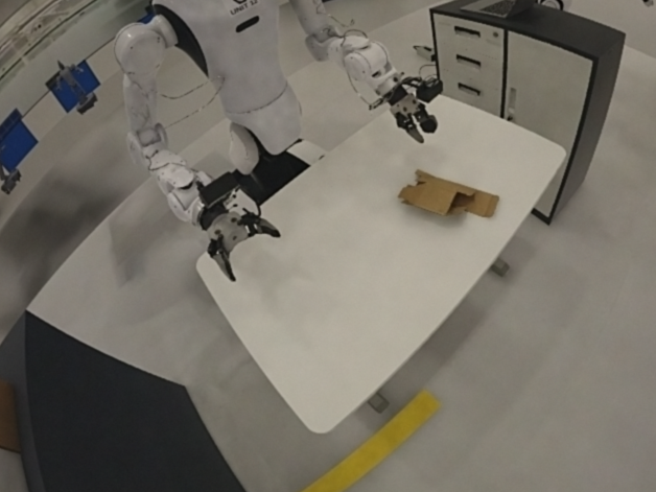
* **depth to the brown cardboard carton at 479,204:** 72.5 centimeters
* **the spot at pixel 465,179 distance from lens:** 78.2 centimeters
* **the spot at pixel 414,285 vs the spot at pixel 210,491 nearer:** The spot at pixel 414,285
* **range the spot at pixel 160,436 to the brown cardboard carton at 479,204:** 129.3 centimeters
